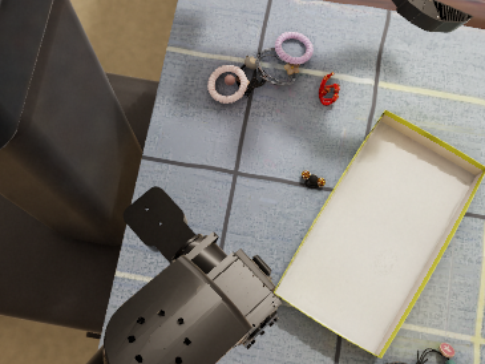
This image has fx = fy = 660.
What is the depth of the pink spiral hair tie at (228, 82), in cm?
89.7
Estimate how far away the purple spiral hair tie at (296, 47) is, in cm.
92.8
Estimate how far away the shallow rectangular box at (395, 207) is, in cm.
87.5
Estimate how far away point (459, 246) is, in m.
0.870
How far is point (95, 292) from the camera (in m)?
1.122
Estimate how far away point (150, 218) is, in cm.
63.3
